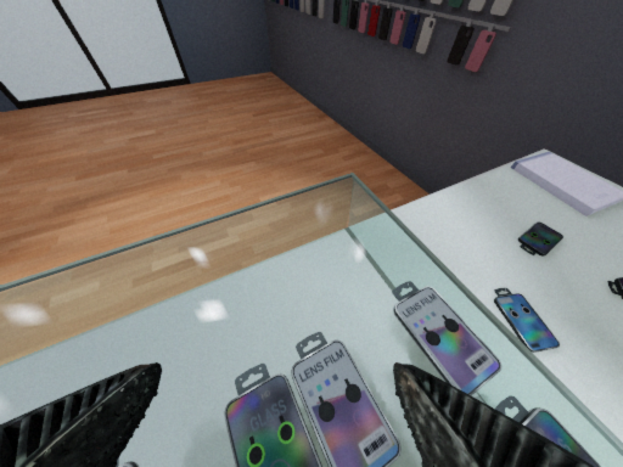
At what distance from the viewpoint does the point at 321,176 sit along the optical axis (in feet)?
6.15

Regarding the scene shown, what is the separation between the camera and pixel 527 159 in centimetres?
65.9

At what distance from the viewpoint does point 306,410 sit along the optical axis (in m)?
0.19

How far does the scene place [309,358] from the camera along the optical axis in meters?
0.21

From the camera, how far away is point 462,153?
1434mm

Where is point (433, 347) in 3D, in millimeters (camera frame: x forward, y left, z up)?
(216, -116, -108)

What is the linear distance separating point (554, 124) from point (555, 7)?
44.3 cm

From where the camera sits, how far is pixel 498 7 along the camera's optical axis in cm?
102.9

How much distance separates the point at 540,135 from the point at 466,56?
0.57 meters

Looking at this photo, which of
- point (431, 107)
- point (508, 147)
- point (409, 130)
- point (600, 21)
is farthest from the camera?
point (409, 130)

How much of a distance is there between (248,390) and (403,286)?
7.30 inches

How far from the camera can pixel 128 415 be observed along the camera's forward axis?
6.4cm

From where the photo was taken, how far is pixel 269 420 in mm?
181

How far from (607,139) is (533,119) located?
271 millimetres

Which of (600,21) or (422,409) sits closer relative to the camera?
(422,409)

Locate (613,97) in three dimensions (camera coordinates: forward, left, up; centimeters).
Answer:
(86.7, -114.9, 51.6)

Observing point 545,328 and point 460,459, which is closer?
point 460,459

